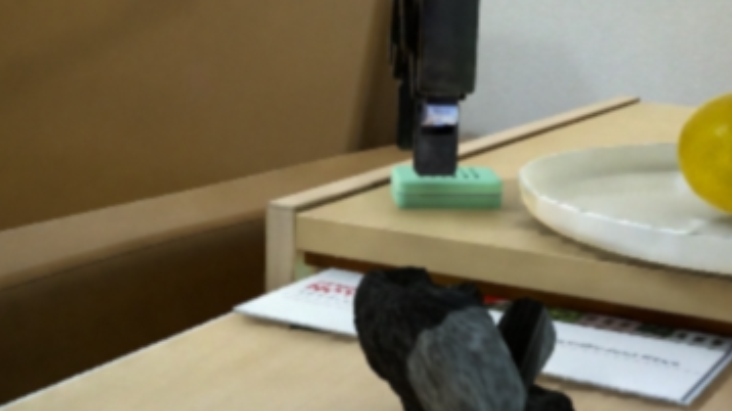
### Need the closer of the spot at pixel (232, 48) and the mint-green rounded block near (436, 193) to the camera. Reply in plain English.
The closer one is the mint-green rounded block near (436, 193).

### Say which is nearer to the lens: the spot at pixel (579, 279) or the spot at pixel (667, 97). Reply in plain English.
Should be the spot at pixel (579, 279).

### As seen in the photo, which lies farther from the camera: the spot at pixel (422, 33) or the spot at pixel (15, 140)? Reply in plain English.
The spot at pixel (15, 140) is more distant.

